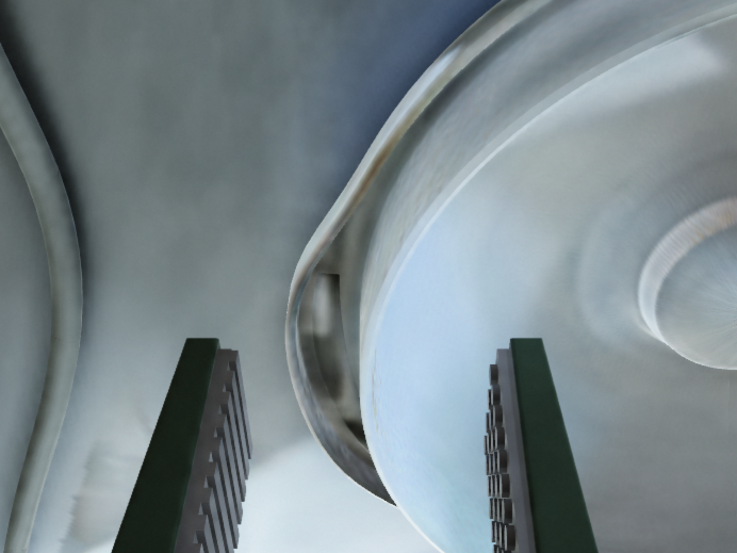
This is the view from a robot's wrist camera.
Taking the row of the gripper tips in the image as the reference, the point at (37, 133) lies above it.
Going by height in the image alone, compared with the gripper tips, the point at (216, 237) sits higher.
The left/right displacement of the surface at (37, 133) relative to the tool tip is 5.3 centimeters left.
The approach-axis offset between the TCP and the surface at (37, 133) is 3.4 centimeters.
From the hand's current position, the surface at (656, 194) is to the right.
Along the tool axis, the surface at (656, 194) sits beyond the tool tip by 3.6 centimeters.
